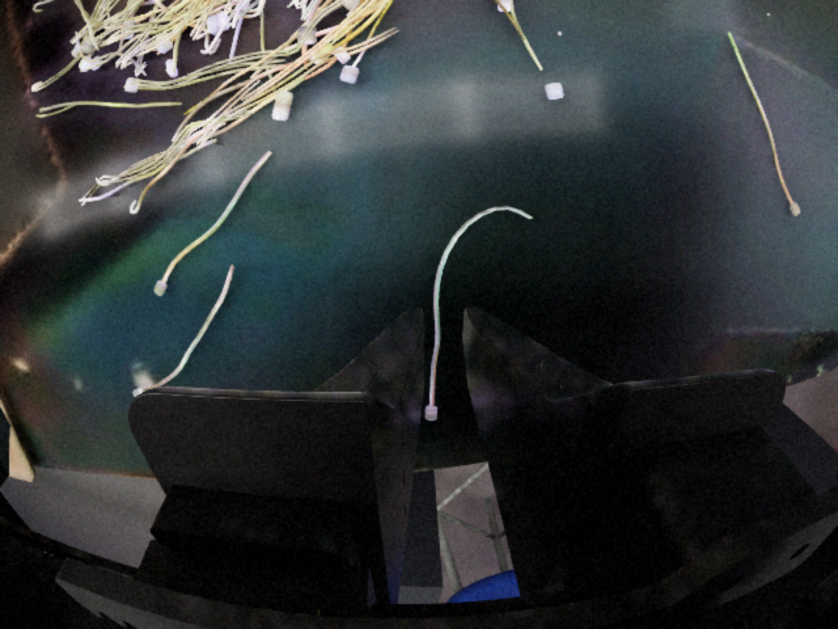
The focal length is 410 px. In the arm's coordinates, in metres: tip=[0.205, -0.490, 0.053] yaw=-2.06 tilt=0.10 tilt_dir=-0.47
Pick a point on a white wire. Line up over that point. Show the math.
White wire: pixel (432, 414)
Spot straight below the gripper: (439, 309)
Offset right in the image ≈ -0.003 m
Offset up in the image ≈ -0.035 m
Image right, in the arm's axes = (cos(yaw), sin(yaw)) = (cos(-2.06), sin(-2.06)) = (-0.470, -0.883)
Image up, in the arm's axes = (-sin(yaw), cos(yaw)) = (0.883, -0.470)
Move = offset right × image right + offset up × image up = -0.003 × (-0.470, -0.883) + (-0.035) × (0.883, -0.470) = (-0.029, 0.019) m
Target = tip + move = (0.205, -0.490) + (-0.029, 0.019) = (0.176, -0.471) m
Length of the move = √((-0.029)² + 0.019²) = 0.035 m
Lined up before the move (within 0.02 m)? 0.035 ≥ 0.02, so no
